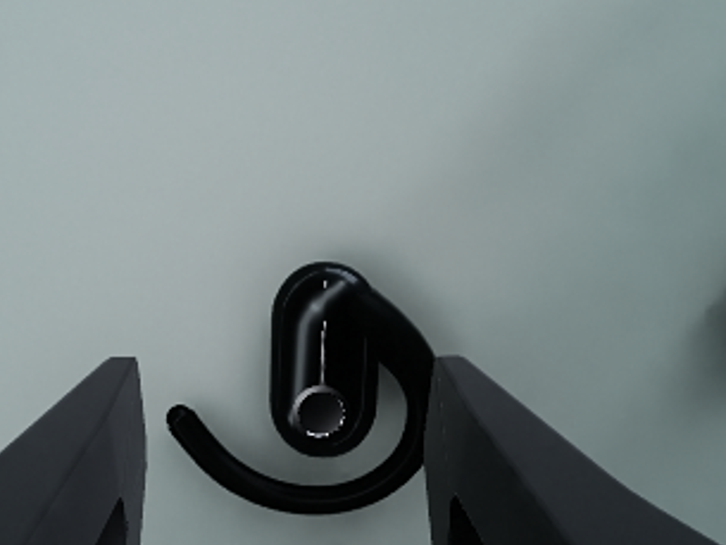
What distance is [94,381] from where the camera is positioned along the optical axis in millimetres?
83

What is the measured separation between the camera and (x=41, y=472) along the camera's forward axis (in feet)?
0.209

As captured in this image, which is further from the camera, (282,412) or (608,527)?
(282,412)

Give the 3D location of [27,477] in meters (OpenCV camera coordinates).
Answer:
(-0.024, 0.014, 0.063)

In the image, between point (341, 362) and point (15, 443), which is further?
point (341, 362)

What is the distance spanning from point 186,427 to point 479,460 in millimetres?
78

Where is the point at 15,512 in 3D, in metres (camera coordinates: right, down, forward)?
(-0.022, 0.016, 0.058)

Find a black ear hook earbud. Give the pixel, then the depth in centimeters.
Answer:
(327, 412), 13.9 centimeters

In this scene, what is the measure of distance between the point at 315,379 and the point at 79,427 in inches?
2.68

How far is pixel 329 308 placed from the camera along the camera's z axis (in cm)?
13.7

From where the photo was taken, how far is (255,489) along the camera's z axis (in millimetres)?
145

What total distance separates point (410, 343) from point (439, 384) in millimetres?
46

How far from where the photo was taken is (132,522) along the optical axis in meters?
0.088

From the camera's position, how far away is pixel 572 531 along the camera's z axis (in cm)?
5.8

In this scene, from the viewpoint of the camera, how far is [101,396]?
0.080 m

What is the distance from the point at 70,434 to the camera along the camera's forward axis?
0.071m

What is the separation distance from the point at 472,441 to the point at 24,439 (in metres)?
0.036

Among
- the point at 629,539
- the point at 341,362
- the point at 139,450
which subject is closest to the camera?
the point at 629,539
